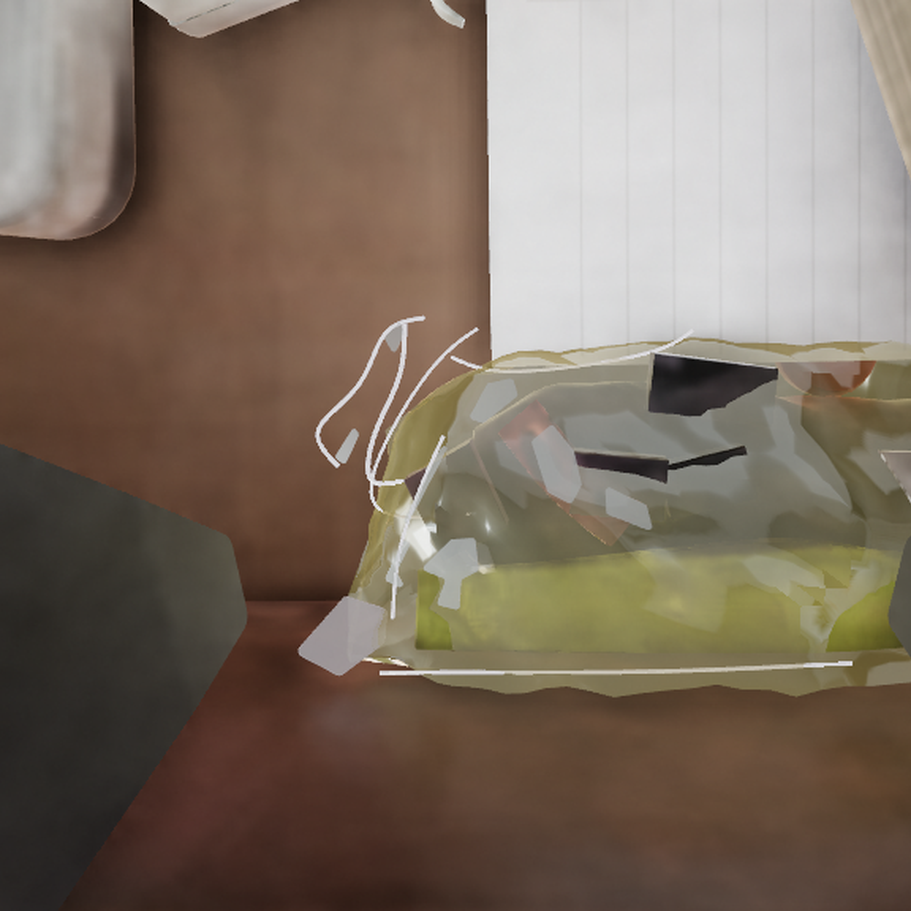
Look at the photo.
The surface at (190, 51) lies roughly 111 mm from the fingertips.
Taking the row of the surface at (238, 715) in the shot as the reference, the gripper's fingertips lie above it.
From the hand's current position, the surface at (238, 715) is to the left.
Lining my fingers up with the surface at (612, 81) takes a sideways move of 8 mm to the right.
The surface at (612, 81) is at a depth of 112 mm.
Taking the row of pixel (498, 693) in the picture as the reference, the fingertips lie above it.
